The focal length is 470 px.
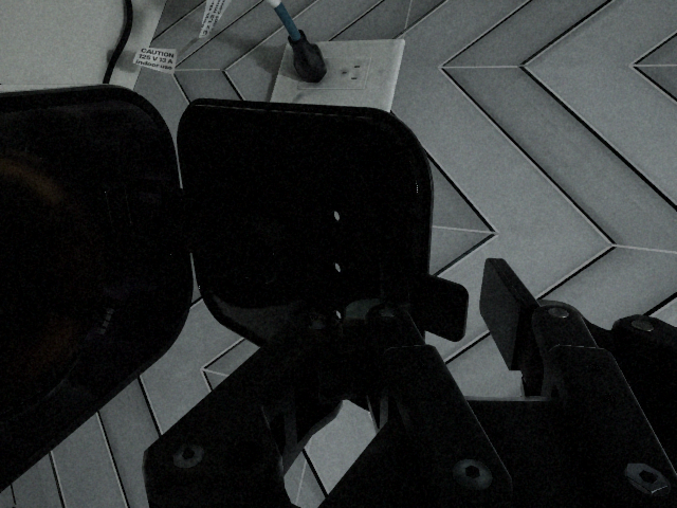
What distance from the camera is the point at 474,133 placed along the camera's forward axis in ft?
1.271

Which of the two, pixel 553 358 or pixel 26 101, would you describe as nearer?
pixel 553 358

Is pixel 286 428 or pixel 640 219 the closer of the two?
pixel 286 428

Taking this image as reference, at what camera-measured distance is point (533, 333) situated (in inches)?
4.94

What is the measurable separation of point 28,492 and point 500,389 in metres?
0.411

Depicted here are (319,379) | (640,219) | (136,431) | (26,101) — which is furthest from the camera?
(136,431)

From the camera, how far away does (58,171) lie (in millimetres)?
201

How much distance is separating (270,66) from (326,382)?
0.427 meters

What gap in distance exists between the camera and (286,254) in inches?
7.93

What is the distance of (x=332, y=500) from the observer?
75 millimetres

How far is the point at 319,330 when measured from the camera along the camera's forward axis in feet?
0.385

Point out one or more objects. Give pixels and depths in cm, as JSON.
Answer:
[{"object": "blue-grey cable", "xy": [280, 12], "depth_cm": 38.1}, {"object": "coffee maker power cord", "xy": [110, 66], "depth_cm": 49.0}]

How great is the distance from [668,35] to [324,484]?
428mm

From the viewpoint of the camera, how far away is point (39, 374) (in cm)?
21.0

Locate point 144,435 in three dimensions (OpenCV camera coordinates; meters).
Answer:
(-0.163, 0.152, 0.396)

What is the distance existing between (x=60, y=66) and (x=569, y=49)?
45.6cm

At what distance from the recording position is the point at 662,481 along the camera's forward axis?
7.0cm

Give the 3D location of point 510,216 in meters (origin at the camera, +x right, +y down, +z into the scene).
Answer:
(0.131, -0.029, 0.358)
